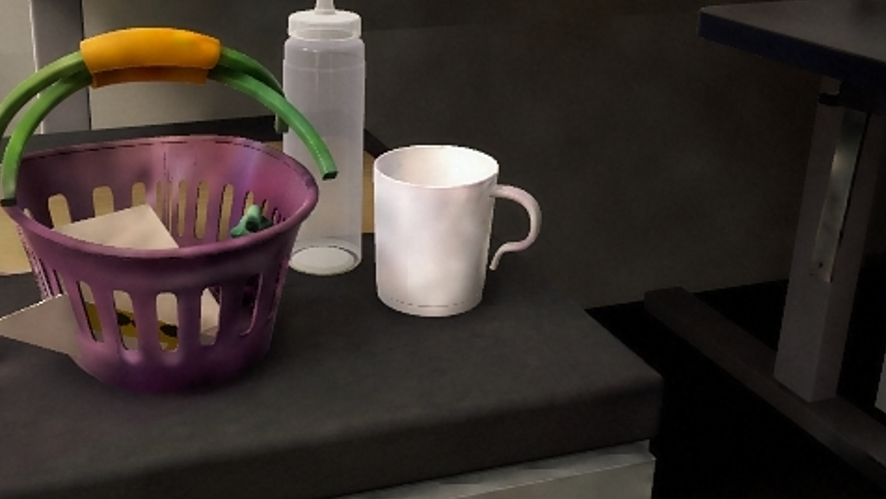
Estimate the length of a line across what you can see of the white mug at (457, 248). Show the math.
Physical size: about 10.2 cm
Edge pixels: (457, 147), (457, 312)
Size in pixels = 312 - 147 = 165 px
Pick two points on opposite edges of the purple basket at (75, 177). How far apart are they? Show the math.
Physical size: about 19.0 cm
Edge pixels: (91, 37), (255, 364)
Size in pixels = sqrt((255 - 91)^2 + (364 - 37)^2) = 366 px
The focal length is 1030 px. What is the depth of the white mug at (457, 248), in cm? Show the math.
Distance from the camera = focal length * physical size / size in pixels = 1030 * 10.2 / 165 = 63.7 cm
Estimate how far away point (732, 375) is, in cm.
166.9
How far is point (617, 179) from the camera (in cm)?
182.9
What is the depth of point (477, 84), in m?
1.688
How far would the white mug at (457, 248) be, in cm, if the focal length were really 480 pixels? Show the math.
Distance from the camera = focal length * physical size / size in pixels = 480 * 10.2 / 165 = 29.7 cm
